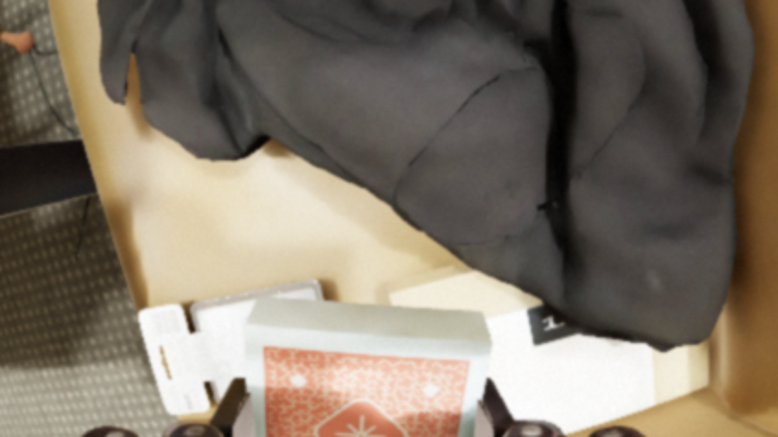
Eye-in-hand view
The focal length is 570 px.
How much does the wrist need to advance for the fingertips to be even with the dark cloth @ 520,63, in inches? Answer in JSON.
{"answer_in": 5.2}
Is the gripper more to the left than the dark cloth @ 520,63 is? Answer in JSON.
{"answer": true}
